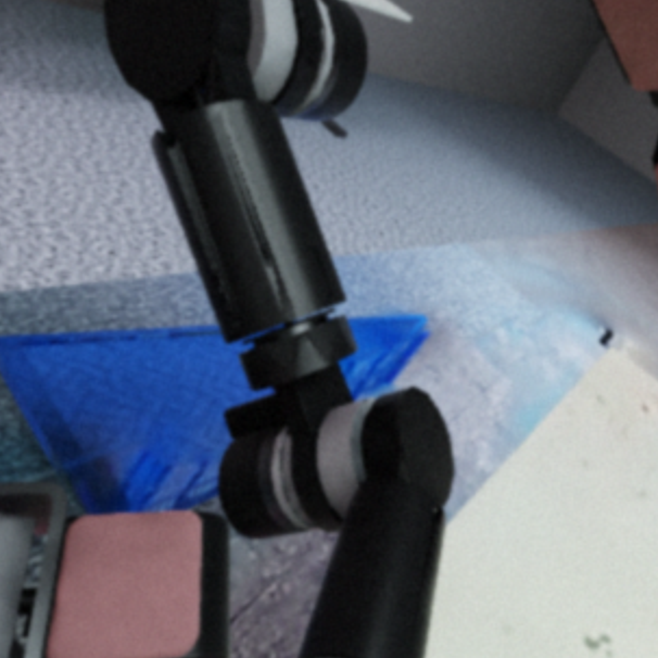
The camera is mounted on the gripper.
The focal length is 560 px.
the surface at column 142, row 572-the surface at column 198, row 244 closer to camera ... The surface at column 142, row 572.
the surface at column 148, row 524-the surface at column 352, row 583 closer to camera ... The surface at column 148, row 524.
the surface at column 111, row 530-the surface at column 250, row 146 closer to camera ... The surface at column 111, row 530.
straight-line distance the surface at column 142, row 572 to the surface at column 250, row 146 ... 0.256 metres.
the surface at column 148, row 524 distance from the surface at column 198, row 244 ... 0.239 metres.
camera-to-surface at column 287, row 220 distance ... 0.315 metres.
